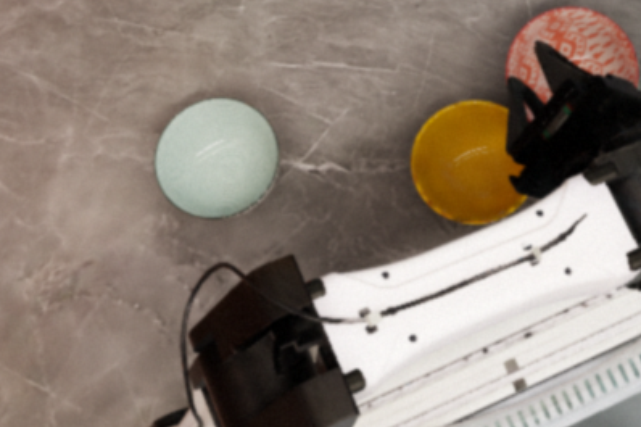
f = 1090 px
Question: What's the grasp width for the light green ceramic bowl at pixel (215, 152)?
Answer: About 0.112 m

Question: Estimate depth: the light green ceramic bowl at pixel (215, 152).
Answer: About 1.026 m

